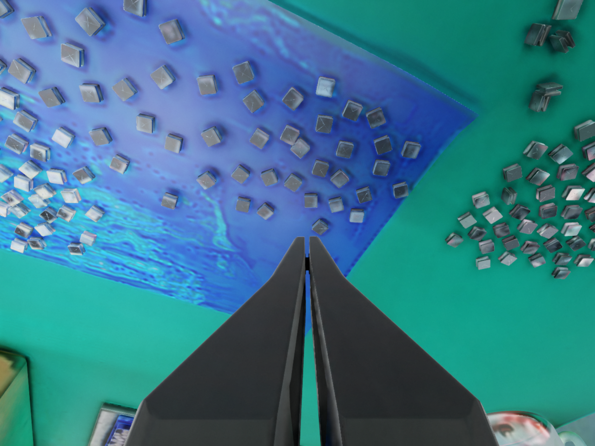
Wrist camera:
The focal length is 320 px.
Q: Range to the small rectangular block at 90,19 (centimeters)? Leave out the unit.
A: 9.8
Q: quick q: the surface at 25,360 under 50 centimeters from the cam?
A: yes
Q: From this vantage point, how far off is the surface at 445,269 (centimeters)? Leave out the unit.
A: 16.8
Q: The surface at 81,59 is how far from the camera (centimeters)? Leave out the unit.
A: 10.9
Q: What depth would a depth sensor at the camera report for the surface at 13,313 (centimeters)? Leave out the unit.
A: 19.5
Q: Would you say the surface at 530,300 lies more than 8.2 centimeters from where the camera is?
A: yes
